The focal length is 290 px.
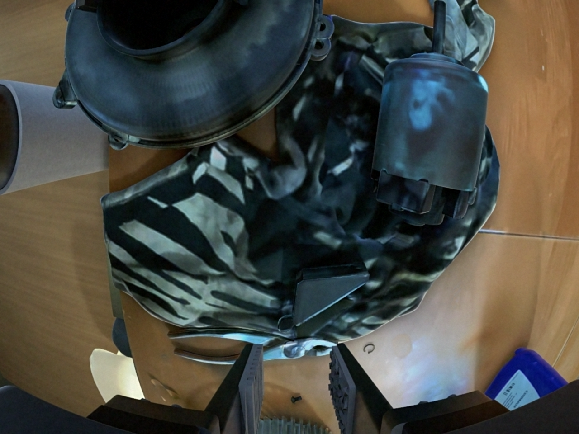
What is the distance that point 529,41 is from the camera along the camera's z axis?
0.585 feet

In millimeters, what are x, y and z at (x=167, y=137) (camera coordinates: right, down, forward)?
(-61, -39, 131)

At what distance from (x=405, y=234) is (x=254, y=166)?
119mm

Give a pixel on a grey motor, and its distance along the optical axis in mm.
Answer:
[410,134], 135 mm

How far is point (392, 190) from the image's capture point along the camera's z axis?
0.150m

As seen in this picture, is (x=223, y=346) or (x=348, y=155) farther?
(x=223, y=346)

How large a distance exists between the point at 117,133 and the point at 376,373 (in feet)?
1.008

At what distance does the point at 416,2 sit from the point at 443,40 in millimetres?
81

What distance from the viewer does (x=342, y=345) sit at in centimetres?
11.0

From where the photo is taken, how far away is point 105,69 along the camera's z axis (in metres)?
0.118

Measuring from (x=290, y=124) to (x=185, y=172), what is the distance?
3.20 inches

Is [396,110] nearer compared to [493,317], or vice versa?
[396,110]

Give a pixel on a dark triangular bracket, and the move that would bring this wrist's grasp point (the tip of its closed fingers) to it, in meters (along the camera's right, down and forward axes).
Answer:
[310,298], offset (0.013, -0.006, 0.092)

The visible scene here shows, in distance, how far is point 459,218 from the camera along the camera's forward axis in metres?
0.147

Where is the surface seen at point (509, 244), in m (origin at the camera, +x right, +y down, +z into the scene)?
(0.219, 0.027, 0.230)

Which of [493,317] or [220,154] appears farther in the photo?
[493,317]

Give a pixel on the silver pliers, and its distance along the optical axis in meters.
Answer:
(277, 344), 0.240 meters

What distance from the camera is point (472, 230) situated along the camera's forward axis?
0.201 m

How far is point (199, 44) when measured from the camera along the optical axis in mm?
117

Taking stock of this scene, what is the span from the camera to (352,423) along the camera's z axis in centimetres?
7.3
